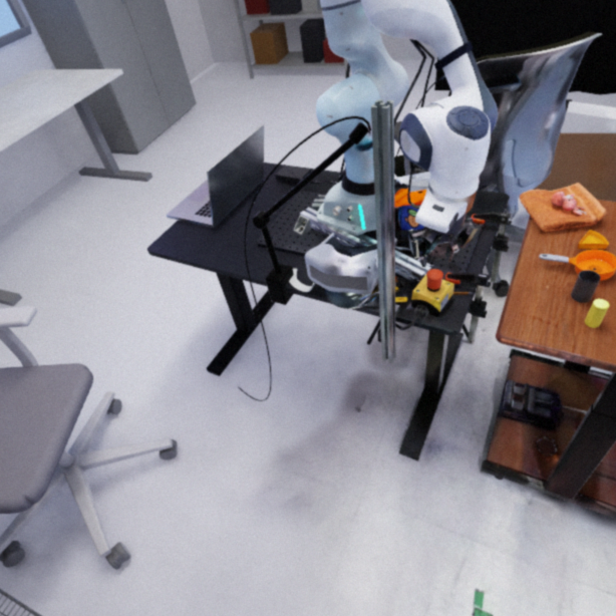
- Along the viewing direction, how far away is the orange pan at pixel (581, 262), in cm? Digits only.
= 111
- Is the chair at pixel (16, 425) in front of the surface at (517, 389), as seen from the camera? Reply YES or NO.
= YES.
- Estimate the camera's range to the laptop at pixel (244, 171). I need it in cm. Digits only.
= 149
- What's the spatial distance between the orange pan at pixel (581, 262) and the surface at (500, 141), in cm? Digits only.
= 64
- Tell me the distance from the viewpoint to the surface at (31, 395). I need it in cm. Digits only.
= 139
- What's the range from the camera to the surface at (14, 548), in cm? Digits only.
= 150
